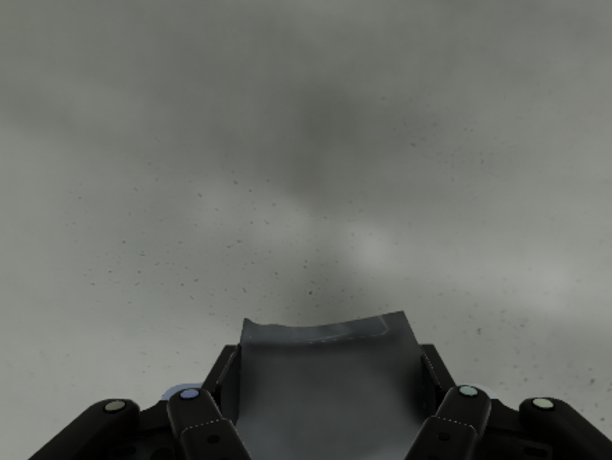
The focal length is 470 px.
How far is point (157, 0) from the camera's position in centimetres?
22.9

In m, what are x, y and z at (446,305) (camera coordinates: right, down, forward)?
(0.083, 0.044, 0.270)

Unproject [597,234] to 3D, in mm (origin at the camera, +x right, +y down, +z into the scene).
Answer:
(161, 2, 248)

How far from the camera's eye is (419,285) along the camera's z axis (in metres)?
0.27

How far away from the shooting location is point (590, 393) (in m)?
0.28

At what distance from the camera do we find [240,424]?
16.3cm

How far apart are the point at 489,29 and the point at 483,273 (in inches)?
5.06

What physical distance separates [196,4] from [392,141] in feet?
0.38

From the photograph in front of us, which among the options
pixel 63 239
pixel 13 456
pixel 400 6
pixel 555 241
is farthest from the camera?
pixel 13 456

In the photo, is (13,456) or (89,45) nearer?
(89,45)

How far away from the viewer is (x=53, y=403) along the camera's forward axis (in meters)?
0.32

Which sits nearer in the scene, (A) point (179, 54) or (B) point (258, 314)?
(A) point (179, 54)

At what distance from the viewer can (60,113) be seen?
251 mm

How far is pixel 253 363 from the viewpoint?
16.7cm

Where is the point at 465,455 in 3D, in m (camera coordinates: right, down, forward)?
(0.034, 0.048, 0.097)

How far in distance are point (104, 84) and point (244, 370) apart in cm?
16.7

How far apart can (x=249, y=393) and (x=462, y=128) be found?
165mm

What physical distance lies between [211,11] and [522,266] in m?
0.21

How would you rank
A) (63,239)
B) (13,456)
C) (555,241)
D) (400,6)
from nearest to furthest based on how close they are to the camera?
1. (400,6)
2. (555,241)
3. (63,239)
4. (13,456)

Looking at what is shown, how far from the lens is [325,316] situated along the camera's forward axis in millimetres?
278

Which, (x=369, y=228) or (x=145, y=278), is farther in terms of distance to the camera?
(x=145, y=278)

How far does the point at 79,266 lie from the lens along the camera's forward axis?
0.28m

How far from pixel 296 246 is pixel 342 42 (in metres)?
0.11
